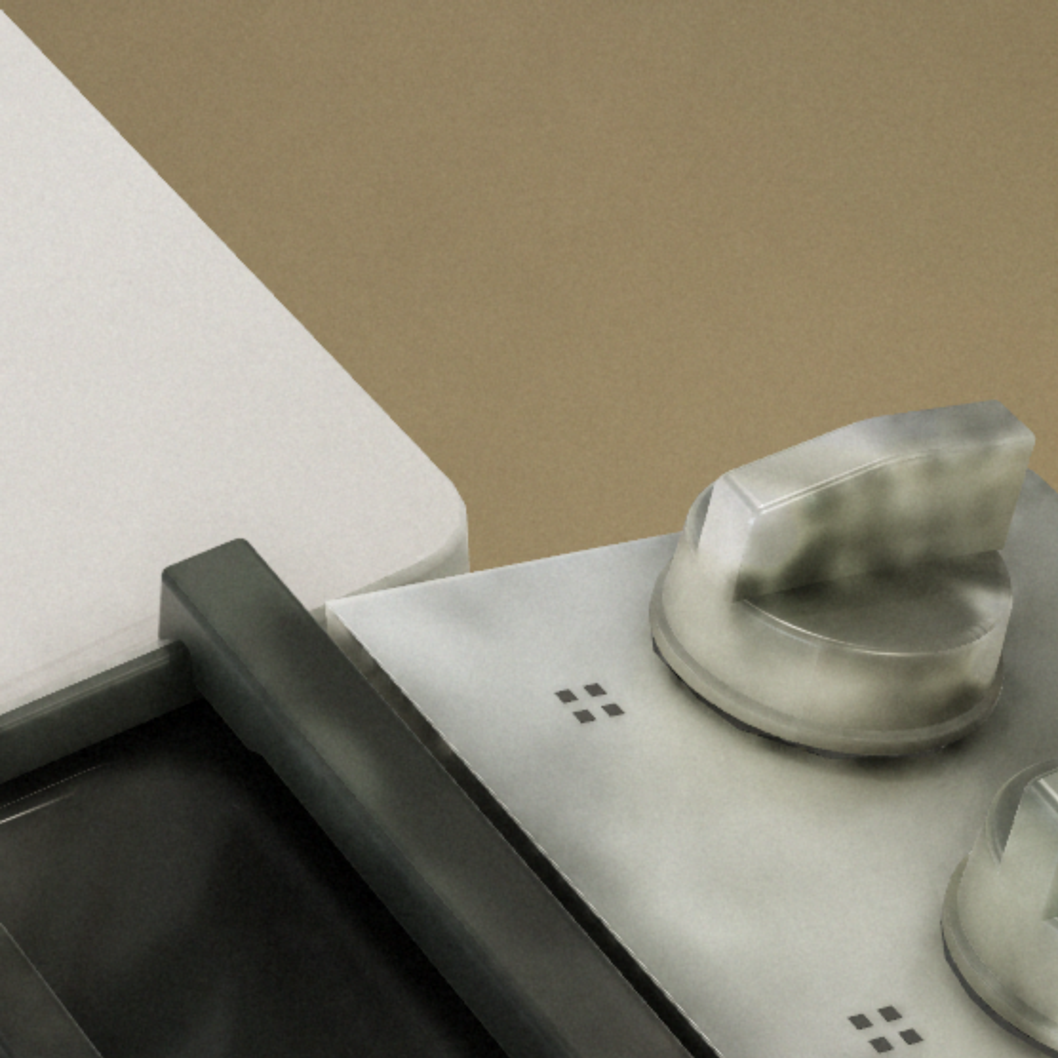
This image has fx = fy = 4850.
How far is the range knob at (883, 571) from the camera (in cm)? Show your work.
True span ≈ 5.0 cm
Opposite edges: (677, 544), (1011, 588)
Apparent span = √((1011 − 677)² + (588 − 544)²) = 337 px
Depth = focal length × true span / apparent span = 4850 × 5.0 / 337 = 72.0 cm
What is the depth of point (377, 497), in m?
0.742
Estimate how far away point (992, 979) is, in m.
0.661
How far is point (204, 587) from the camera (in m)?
0.685
